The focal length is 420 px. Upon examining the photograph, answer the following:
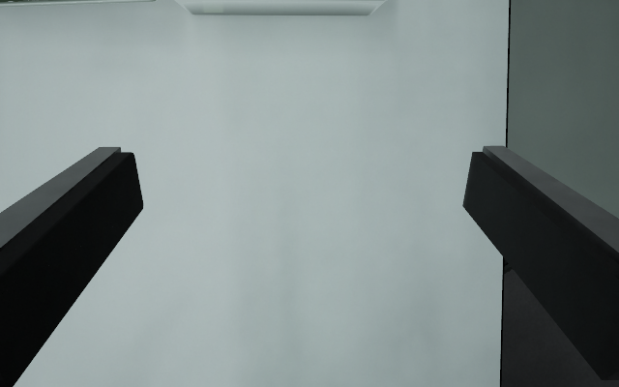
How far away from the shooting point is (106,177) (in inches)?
2.73

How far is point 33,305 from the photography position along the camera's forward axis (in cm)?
5.0

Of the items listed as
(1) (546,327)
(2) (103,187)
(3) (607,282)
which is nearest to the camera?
(3) (607,282)

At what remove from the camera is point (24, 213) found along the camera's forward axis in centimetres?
5.6

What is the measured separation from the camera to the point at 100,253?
0.067 meters

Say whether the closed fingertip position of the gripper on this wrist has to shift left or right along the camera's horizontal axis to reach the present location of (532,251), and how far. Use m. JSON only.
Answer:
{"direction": "right", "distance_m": 0.034}

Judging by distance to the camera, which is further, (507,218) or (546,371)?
(546,371)

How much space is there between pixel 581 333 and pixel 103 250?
69 millimetres

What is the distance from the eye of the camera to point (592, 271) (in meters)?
0.049

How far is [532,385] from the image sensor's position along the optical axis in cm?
66.6

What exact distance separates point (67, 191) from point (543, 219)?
70 millimetres

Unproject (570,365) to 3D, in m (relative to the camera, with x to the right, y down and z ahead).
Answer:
(0.418, 0.275, 0.667)

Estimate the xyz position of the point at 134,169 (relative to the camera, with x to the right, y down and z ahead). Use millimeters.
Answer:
(-34, -5, 81)

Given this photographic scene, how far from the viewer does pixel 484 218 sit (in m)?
0.077

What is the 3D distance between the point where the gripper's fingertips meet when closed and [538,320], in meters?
0.708

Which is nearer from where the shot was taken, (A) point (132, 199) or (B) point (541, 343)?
(A) point (132, 199)

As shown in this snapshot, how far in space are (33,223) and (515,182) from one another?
0.235ft

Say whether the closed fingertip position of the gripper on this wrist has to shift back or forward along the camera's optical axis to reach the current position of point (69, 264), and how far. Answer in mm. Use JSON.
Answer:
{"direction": "back", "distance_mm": 27}

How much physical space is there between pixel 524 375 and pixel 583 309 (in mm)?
741

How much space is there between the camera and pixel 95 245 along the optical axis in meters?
0.065

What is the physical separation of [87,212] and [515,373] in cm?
75.7

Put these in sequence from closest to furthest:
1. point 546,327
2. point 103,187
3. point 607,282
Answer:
point 607,282, point 103,187, point 546,327

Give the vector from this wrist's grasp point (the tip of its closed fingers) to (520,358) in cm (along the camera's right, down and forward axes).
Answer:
(33.7, 26.5, 57.7)

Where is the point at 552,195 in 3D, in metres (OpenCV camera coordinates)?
(0.036, 0.000, 0.062)

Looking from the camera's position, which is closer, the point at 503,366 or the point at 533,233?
the point at 533,233

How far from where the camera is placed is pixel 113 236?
0.072 m
